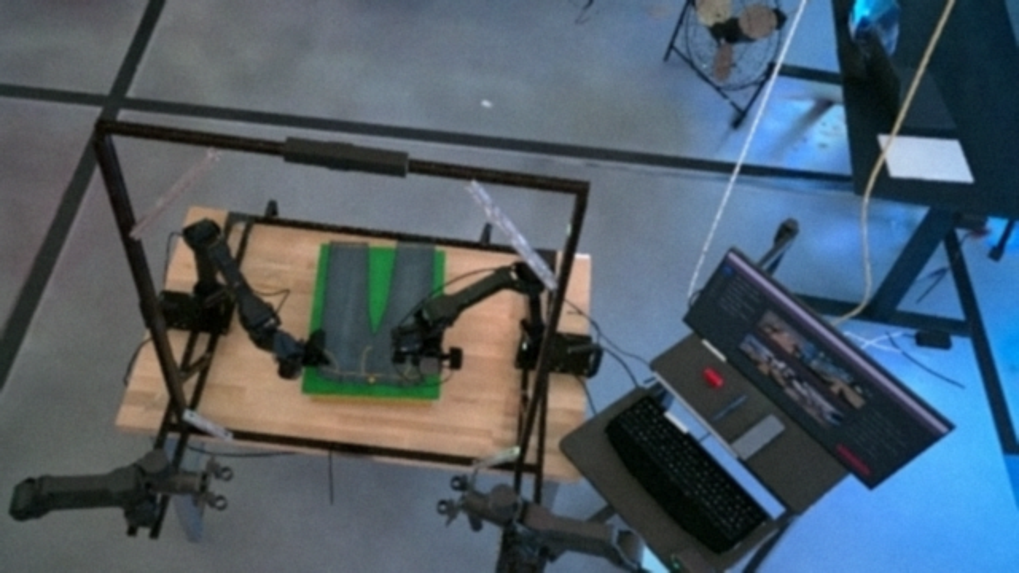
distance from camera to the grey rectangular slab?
That's 2.61 m.
